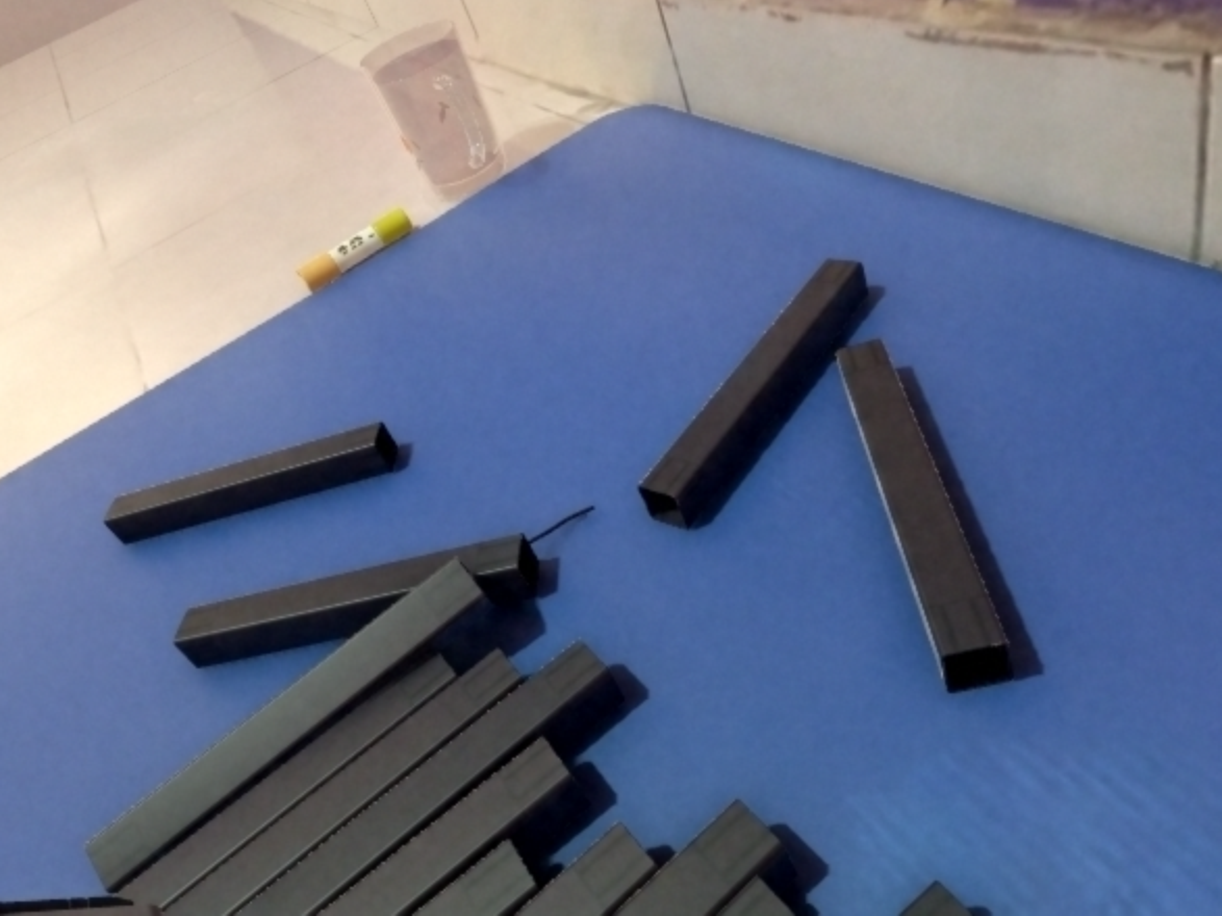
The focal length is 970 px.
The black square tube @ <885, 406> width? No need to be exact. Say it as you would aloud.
two centimetres
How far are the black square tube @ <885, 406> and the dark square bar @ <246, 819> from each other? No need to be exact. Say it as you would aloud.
twenty-nine centimetres
